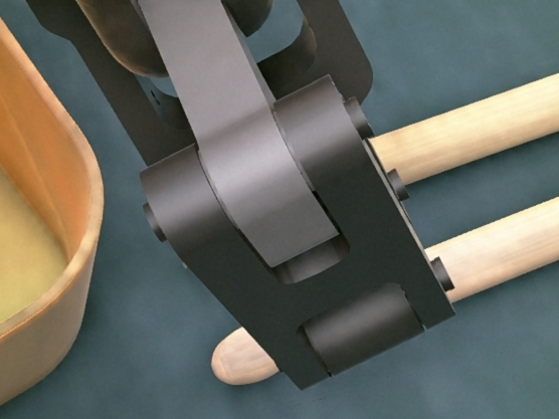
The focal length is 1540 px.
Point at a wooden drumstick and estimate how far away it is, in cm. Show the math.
Pixel: (488, 122)
Edge pixels: (497, 94), (515, 145)
Size in pixels = sqrt((515 - 497)^2 + (145 - 94)^2) = 54 px
Real size: about 1.5 cm
Depth = focal length * real size / size in pixels = 1540 * 1.5 / 54 = 42.8 cm
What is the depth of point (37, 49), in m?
0.437
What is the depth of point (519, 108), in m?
0.413
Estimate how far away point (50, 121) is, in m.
0.366
